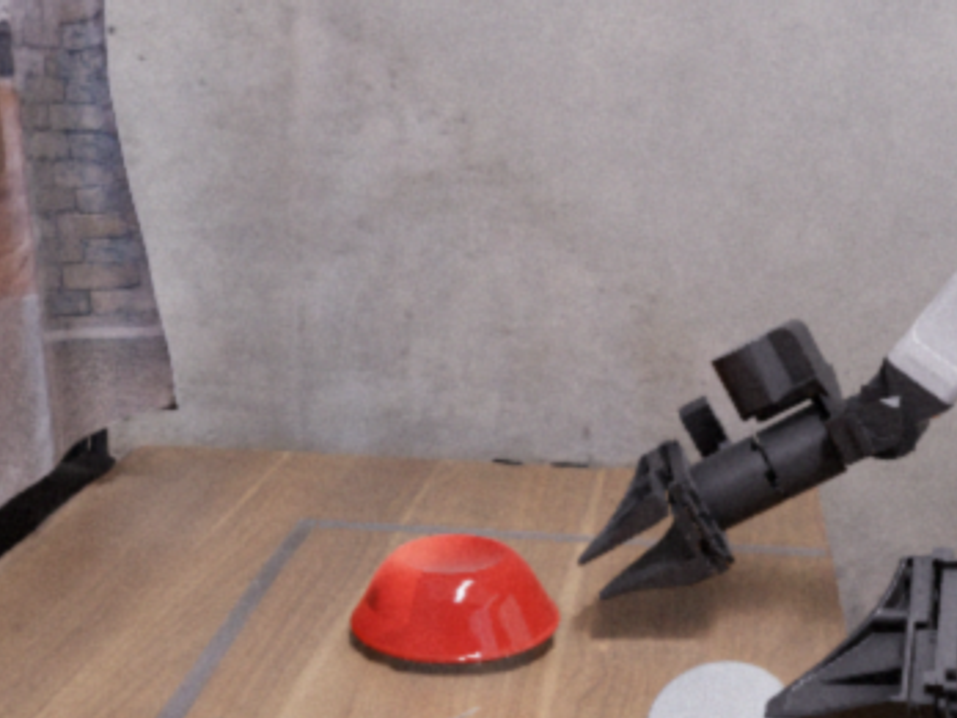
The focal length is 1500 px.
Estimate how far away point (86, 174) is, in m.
1.41
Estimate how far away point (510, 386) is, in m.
1.59
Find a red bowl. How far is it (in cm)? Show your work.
Position in the image: (433, 592)
Edge pixels: (360, 598), (550, 598)
Apparent size = 550 - 360 = 190 px
Physical size ≈ 14.6 cm
Depth = focal length × physical size / apparent size = 1500 × 14.6 / 190 = 115.3 cm
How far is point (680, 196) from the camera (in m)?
1.49
